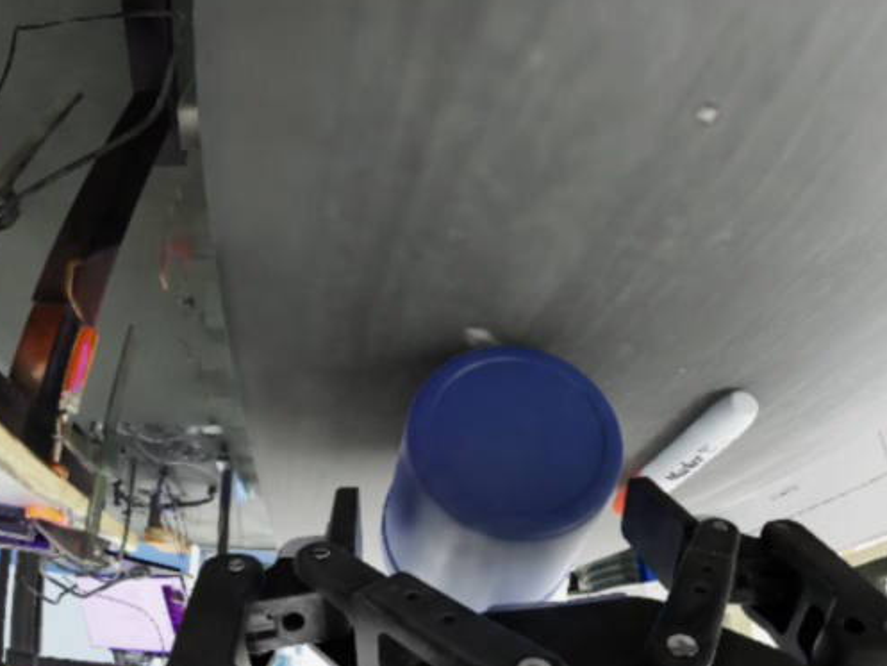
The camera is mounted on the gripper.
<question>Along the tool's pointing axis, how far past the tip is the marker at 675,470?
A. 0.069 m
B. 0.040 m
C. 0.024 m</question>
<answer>B.</answer>
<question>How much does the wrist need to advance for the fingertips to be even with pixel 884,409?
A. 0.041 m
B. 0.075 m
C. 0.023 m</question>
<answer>A.</answer>
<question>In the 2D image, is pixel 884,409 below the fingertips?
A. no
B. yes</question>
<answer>A.</answer>
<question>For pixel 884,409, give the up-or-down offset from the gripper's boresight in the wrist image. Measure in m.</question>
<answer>0.008 m up.</answer>
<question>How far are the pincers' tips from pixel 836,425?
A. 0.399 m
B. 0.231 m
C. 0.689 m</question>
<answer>B.</answer>
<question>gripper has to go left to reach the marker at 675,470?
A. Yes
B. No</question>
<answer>B.</answer>
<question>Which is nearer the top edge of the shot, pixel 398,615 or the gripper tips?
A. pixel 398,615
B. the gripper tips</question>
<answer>B.</answer>
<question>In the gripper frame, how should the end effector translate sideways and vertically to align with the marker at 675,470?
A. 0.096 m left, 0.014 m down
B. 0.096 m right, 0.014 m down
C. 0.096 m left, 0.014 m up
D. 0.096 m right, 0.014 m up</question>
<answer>B.</answer>
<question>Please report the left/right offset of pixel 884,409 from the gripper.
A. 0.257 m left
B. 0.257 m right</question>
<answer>B.</answer>
